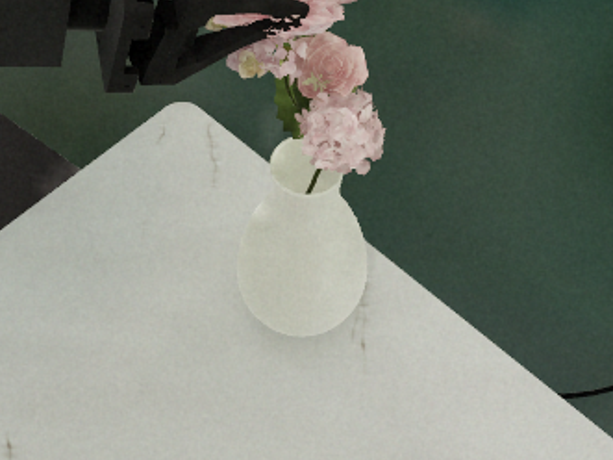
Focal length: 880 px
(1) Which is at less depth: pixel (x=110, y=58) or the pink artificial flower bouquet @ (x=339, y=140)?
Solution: pixel (x=110, y=58)
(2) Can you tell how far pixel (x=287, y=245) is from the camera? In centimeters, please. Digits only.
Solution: 66.3
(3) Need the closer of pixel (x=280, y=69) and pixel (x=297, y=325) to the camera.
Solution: pixel (x=280, y=69)
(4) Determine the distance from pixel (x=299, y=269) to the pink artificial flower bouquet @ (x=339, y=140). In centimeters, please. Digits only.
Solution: 21.2
